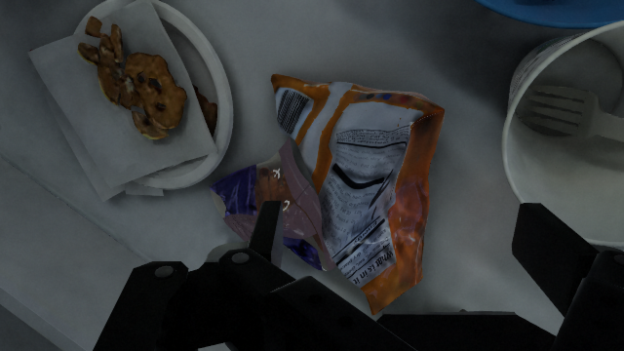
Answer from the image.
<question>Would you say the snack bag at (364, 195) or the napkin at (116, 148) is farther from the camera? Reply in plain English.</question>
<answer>The napkin is deeper.</answer>
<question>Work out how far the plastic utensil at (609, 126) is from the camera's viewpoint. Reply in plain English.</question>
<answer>Approximately 0.201 metres.</answer>
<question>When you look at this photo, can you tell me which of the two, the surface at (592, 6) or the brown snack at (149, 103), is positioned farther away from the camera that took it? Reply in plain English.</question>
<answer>It's the brown snack at (149, 103).</answer>
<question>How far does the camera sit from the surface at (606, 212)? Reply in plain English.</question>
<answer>0.192 metres.</answer>
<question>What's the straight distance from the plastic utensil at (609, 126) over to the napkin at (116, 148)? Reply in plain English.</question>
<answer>Close to 0.334 metres.</answer>
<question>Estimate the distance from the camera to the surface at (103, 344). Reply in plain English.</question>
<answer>Maybe 0.083 metres.</answer>
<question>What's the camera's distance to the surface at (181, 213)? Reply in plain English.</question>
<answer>The surface at (181, 213) sits about 0.389 metres away.</answer>
